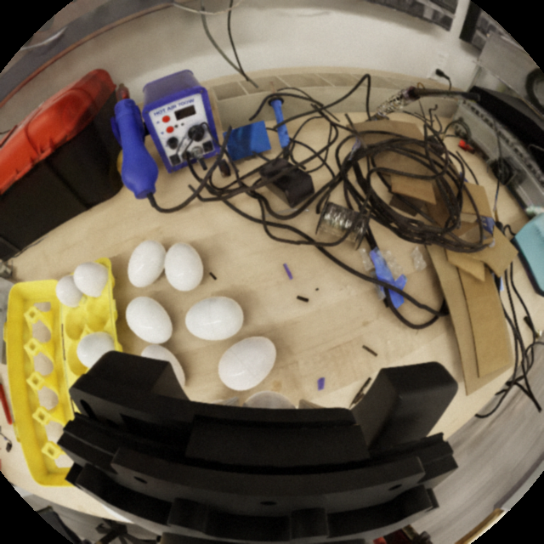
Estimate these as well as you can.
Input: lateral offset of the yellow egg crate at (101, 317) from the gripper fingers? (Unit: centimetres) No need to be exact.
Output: 23 left
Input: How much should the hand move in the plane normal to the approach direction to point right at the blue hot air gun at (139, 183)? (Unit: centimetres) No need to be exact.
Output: 18 left; 16 up
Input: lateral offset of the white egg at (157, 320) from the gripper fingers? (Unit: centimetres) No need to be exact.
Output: 12 left
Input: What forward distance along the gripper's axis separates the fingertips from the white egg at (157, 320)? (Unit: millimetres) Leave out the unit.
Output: 85
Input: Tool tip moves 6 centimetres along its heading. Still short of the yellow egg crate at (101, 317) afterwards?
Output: Yes.
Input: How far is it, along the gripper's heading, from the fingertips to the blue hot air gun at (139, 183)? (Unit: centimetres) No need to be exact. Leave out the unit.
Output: 18
